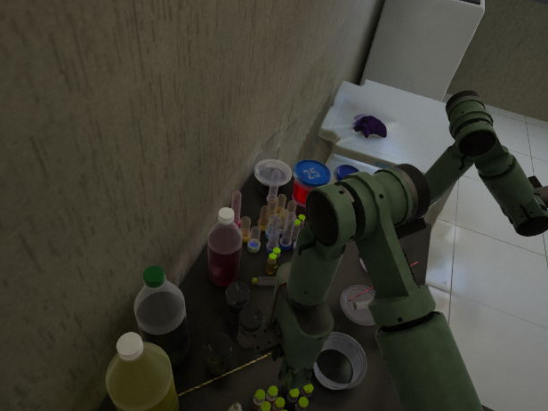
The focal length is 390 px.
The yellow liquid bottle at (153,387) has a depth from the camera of 50 cm.
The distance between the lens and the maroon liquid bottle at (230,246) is 75 cm.
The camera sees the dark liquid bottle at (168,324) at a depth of 59 cm.
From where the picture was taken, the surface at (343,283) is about 90 cm away.
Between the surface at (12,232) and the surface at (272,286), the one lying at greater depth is the surface at (272,286).
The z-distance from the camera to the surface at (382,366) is 77 cm.
